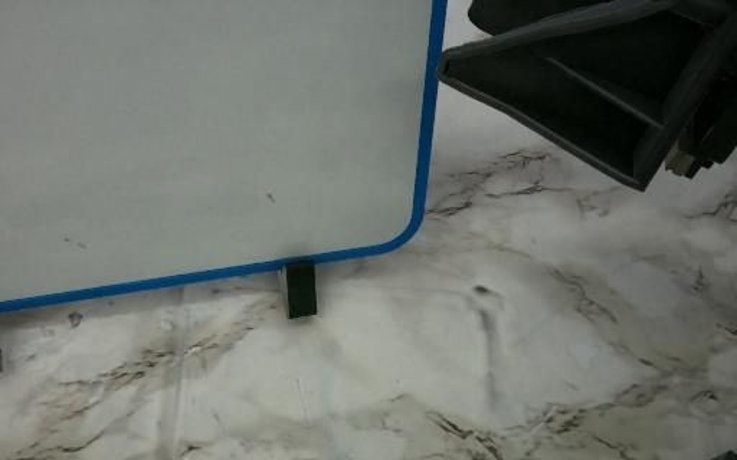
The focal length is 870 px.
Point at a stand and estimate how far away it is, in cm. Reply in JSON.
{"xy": [301, 283], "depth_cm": 40.3}
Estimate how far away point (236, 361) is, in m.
0.41
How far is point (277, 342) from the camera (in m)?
0.41
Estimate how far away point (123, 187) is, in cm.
35.6
